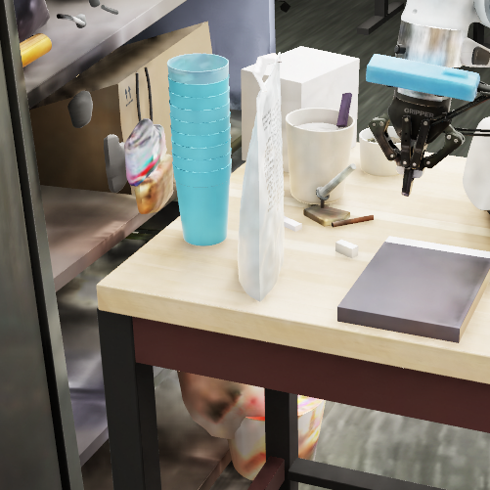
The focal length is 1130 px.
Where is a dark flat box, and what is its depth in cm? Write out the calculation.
Location: (381, 296)
Edge pixels: (358, 276), (480, 298)
Size in pixels = √((480 - 358)² + (298 - 276)²) = 124 px
True size ≈ 15.4 cm
Depth = focal length × true size / size in pixels = 1130 × 15.4 / 124 = 140.3 cm
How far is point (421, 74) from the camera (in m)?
1.355
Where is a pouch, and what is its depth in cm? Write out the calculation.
Location: (260, 175)
Edge pixels: (261, 55), (261, 300)
Size in pixels = 300 - 55 = 245 px
True size ≈ 29.6 cm
Depth = focal length × true size / size in pixels = 1130 × 29.6 / 245 = 136.5 cm
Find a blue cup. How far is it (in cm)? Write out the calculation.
Location: (184, 113)
Edge pixels: (170, 111), (228, 110)
Size in pixels = √((228 - 170)² + (111 - 110)²) = 58 px
True size ≈ 7.4 cm
Depth = focal length × true size / size in pixels = 1130 × 7.4 / 58 = 144.2 cm
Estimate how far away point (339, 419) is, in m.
2.916
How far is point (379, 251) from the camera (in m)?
1.469
